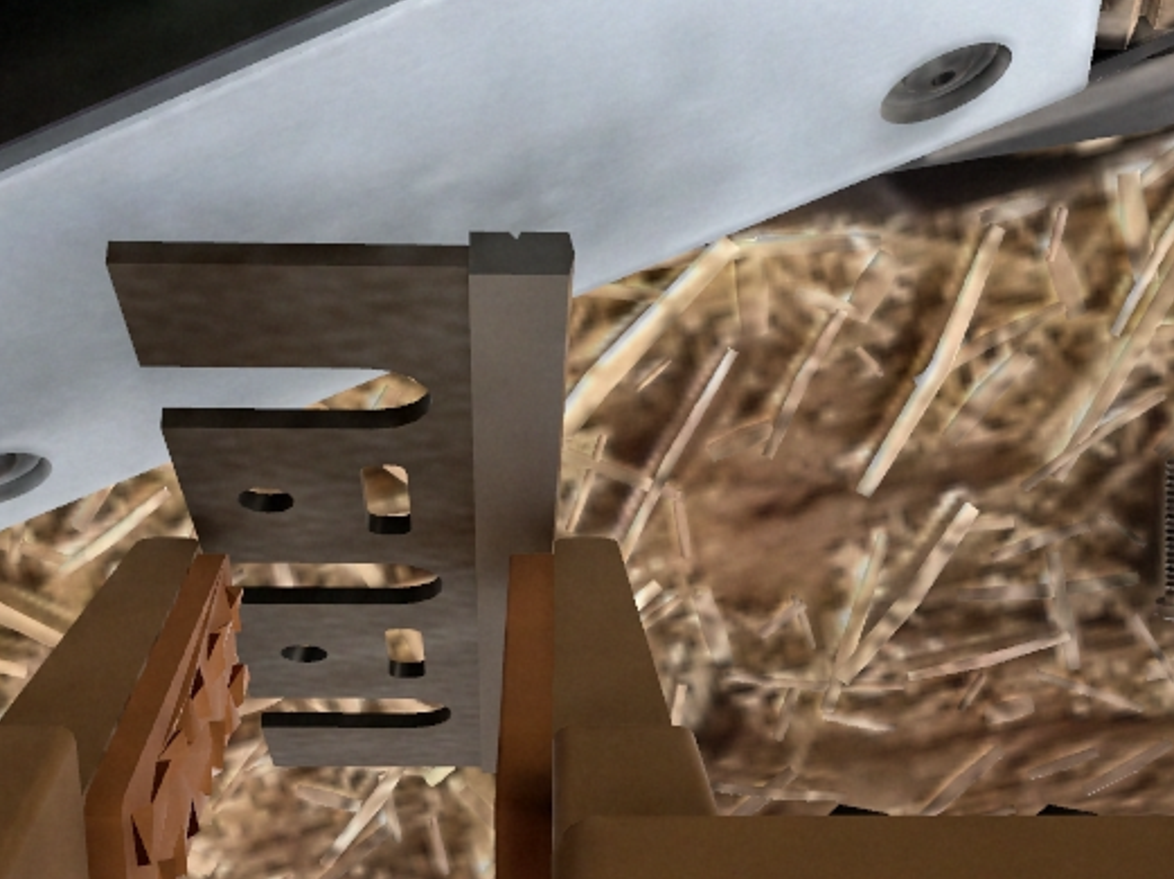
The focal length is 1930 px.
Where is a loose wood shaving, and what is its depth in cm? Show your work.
Position in the image: (873, 481)
Endpoints: (869, 497), (1004, 230)
Apparent size = √((1004 − 869)² + (497 − 230)²) = 299 px
Real size ≈ 4.5 cm
Distance from the camera = focal length × real size ÷ apparent size = 1930 × 4.5 ÷ 299 = 29.0 cm
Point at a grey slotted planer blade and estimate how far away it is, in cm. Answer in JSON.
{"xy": [508, 345], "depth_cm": 10.8}
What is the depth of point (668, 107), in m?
0.200
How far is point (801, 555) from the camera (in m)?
0.312
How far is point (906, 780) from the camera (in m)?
0.318
